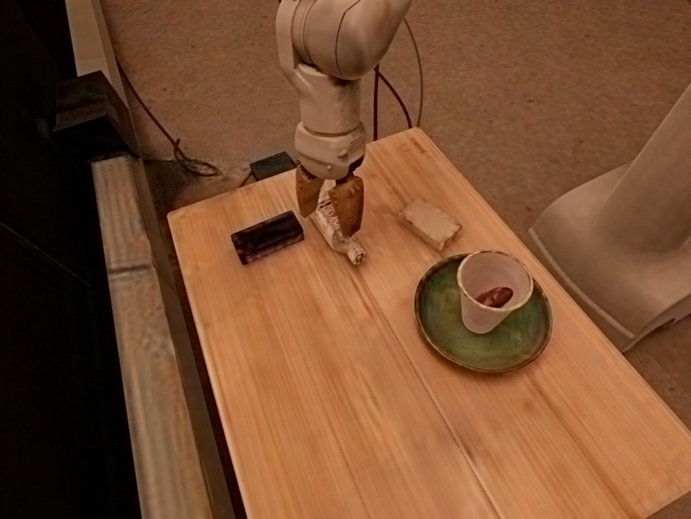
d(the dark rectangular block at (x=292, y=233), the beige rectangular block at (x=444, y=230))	28.2 centimetres.
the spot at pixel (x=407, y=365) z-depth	66.6 centimetres.
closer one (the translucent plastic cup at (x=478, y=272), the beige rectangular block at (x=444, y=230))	The translucent plastic cup.
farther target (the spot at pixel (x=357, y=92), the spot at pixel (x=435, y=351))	The spot at pixel (x=435, y=351).
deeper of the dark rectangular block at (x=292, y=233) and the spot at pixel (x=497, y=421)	The dark rectangular block at (x=292, y=233).
